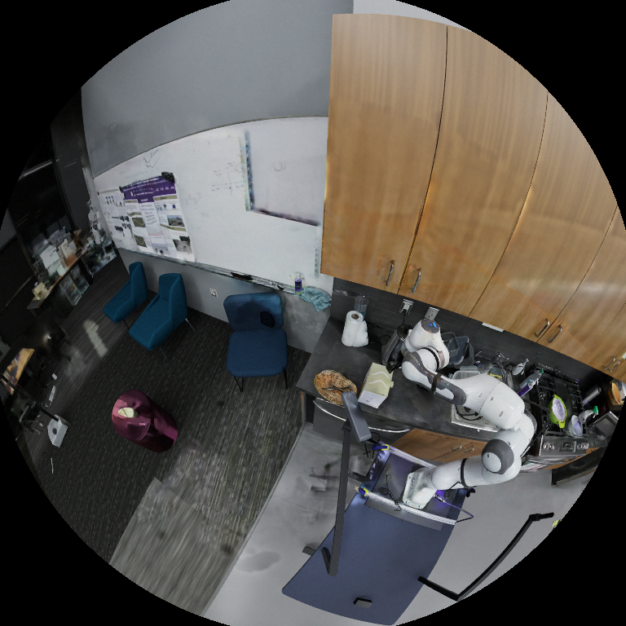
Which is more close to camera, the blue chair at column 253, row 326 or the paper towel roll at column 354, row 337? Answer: The paper towel roll.
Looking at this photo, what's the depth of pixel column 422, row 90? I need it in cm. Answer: Roughly 35.0 cm.
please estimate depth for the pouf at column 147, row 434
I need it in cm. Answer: Roughly 120.2 cm.
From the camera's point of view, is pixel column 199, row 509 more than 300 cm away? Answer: No.
